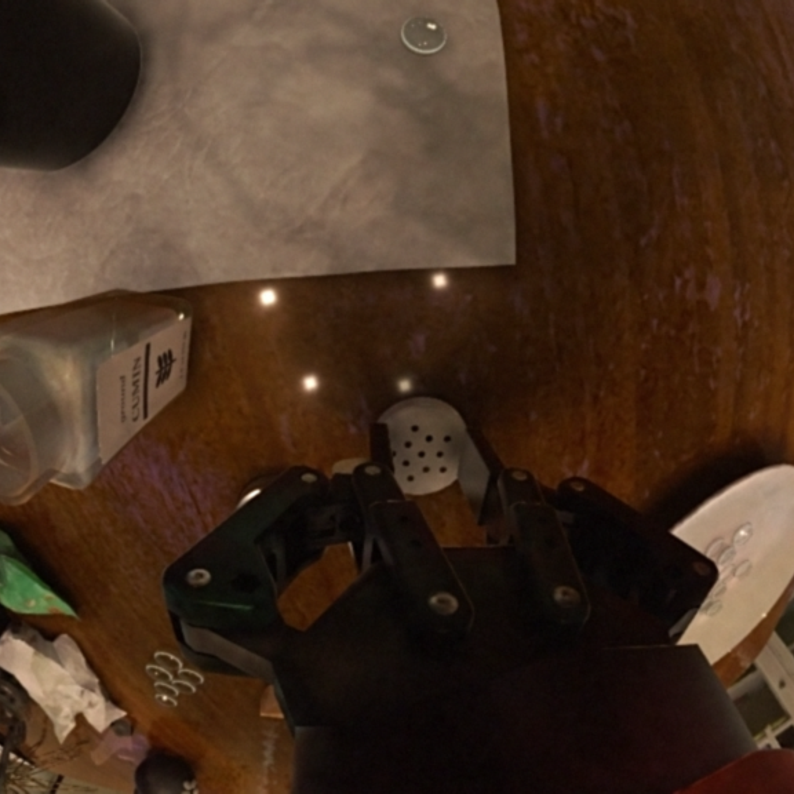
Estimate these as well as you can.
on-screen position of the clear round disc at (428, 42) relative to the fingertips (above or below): Above.
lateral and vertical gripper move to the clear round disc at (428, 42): 0.0 inches to the right / 6.3 inches up.
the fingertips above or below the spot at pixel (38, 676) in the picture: Above.
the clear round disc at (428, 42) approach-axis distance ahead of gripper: 0.3 inches.
